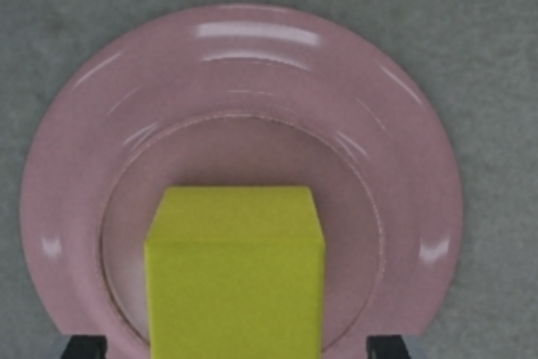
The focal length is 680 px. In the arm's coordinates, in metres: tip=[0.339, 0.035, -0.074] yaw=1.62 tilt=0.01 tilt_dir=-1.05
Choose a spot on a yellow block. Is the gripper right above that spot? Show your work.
Yellow block: pixel (223, 296)
Where the gripper would land: (238, 319)
Error right in the image: about -0.005 m
Error up in the image: about 0.009 m
Image right, in the arm's axes = (cos(yaw), sin(yaw)) = (cos(1.62), sin(1.62)) = (-0.049, 0.999)
Image up, in the arm's axes = (-sin(yaw), cos(yaw)) = (-0.999, -0.049)
Move = error right * image right + error up * image up = -0.005 * (-0.049, 0.999) + 0.009 * (-0.999, -0.049) = (-0.009, -0.005) m
Goal = tip + move = (0.339, 0.035) + (-0.009, -0.005) = (0.330, 0.030) m
Distance to move = sqrt((-0.009)^2 + (-0.005)^2) = 0.010 m
Lined up (within 0.02 m)? 0.010 < 0.02, so yes
